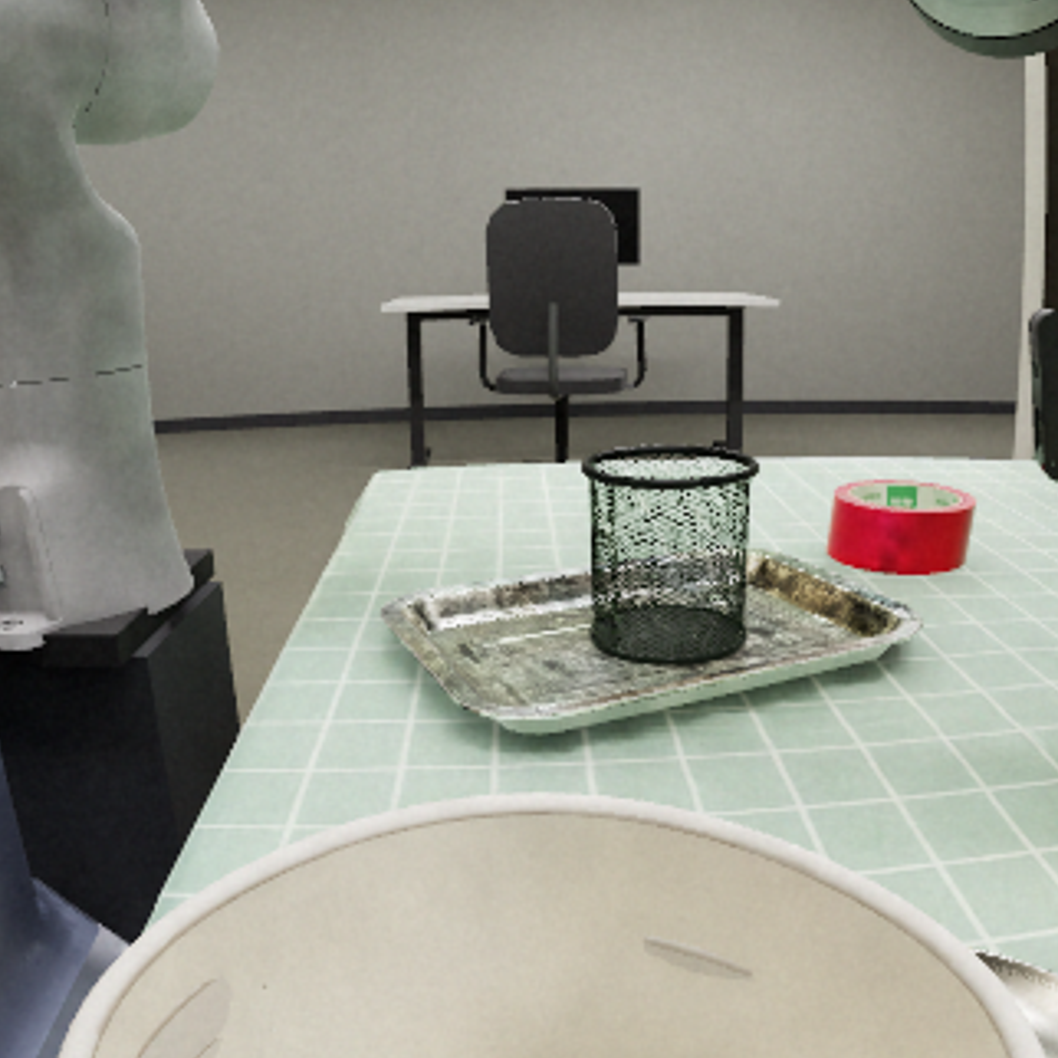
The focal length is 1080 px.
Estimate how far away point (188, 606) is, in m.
0.643
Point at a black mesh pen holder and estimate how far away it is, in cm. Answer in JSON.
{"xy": [721, 645], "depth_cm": 55.2}
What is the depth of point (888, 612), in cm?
56.5
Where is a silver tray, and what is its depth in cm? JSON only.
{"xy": [514, 625], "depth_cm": 59.6}
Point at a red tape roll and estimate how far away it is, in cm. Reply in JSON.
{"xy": [915, 530], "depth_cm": 67.6}
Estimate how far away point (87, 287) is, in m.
0.534
